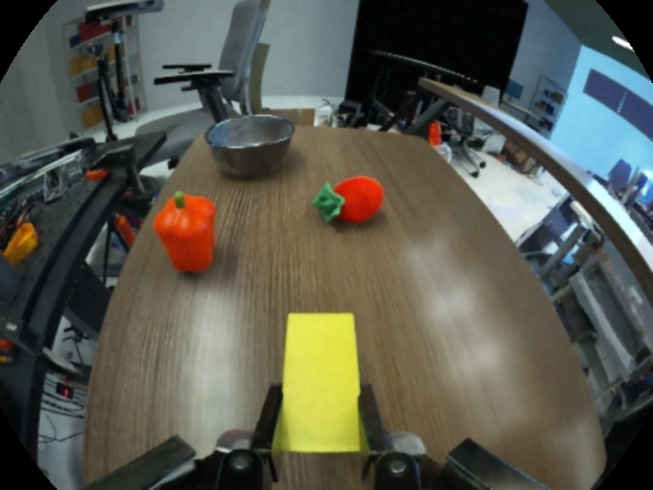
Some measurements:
Does the extended centerline of the gripper come within 0.05 metres of the orange pepper at 197,223? Write 1 for yes and 0 for no.
Answer: 0
How far away does the red tomato at 352,203 sit from the point where this was shot (metres)? Round it.
Answer: 0.23 metres.
Which way, and how far, should the hand shift sideways to be centered on the silver bowl at 253,138 (metres)? Round it.
Answer: Left: 0.11 metres.
How far must the end effector travel sideways and vertically to aim directly at the red tomato at 352,203 (metres)? Round it.
Answer: Right: 0.03 metres, then up: 0.09 metres.
How much more must the gripper move forward for its fingers to be level with the orange pepper at 197,223 (metres)? Round it.
Answer: 0.07 metres.
